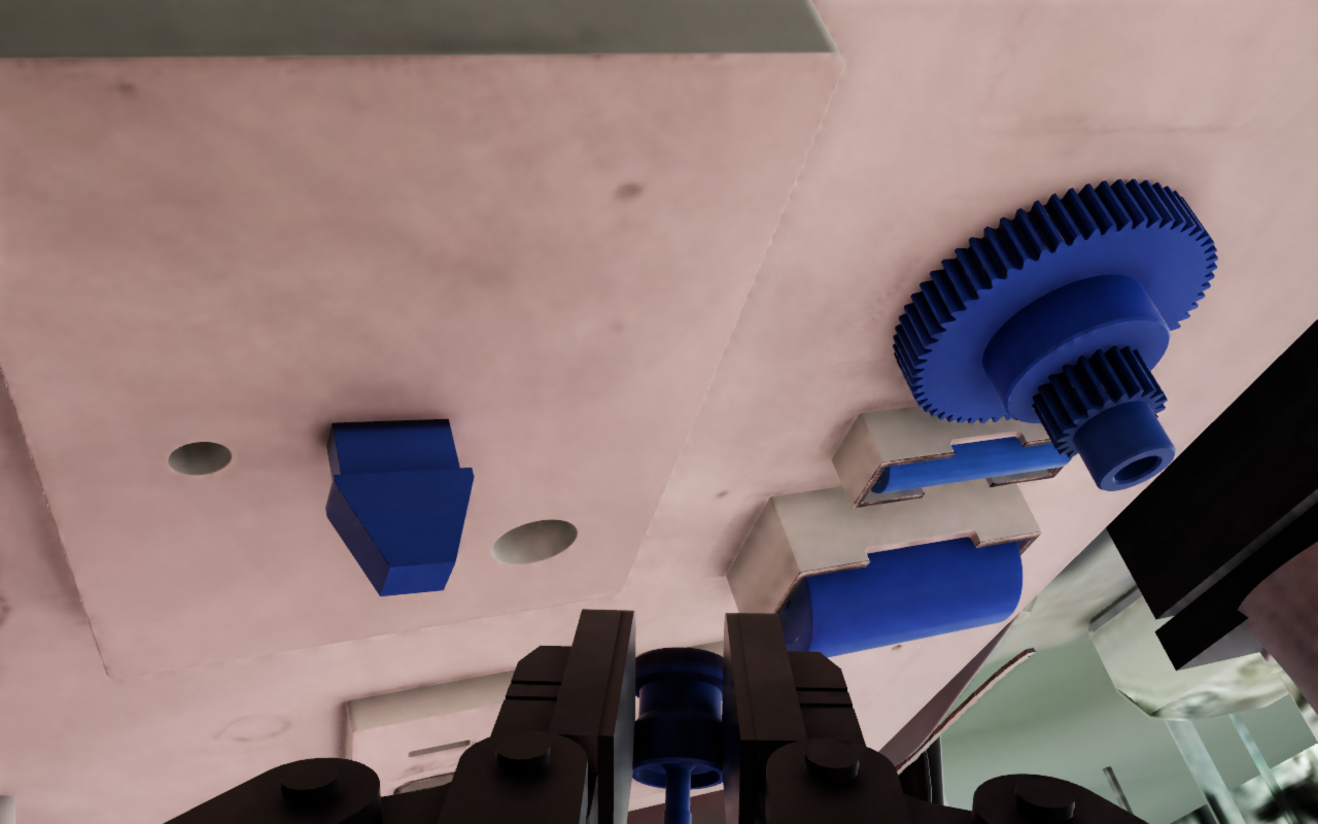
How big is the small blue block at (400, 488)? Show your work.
Real size ≈ 2.8 cm
Opposite edges: (400, 420), (400, 594)
Apparent size = 594 - 420 = 174 px
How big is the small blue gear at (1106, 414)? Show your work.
Real size ≈ 2.6 cm
Opposite edges: (1077, 361), (1143, 481)
Apparent size = √((1143 - 1077)² + (481 - 361)²) = 137 px
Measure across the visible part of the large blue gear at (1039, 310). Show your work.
Real size ≈ 6.0 cm
Opposite edges: (903, 375), (1206, 231)
Apparent size = √((1206 - 903)² + (375 - 231)²) = 335 px
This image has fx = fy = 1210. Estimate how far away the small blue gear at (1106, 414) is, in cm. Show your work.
Distance = focal length × real size / apparent size = 1210 × 2.6 / 137 = 23.0 cm
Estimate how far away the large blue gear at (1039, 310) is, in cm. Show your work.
Distance = focal length × real size / apparent size = 1210 × 6.0 / 335 = 21.7 cm
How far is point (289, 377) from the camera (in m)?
0.174
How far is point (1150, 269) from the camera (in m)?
0.226
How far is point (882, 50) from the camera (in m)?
0.174
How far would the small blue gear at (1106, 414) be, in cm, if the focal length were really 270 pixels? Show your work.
Distance = focal length × real size / apparent size = 270 × 2.6 / 137 = 5.1 cm
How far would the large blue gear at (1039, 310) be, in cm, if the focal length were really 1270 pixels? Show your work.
Distance = focal length × real size / apparent size = 1270 × 6.0 / 335 = 22.7 cm
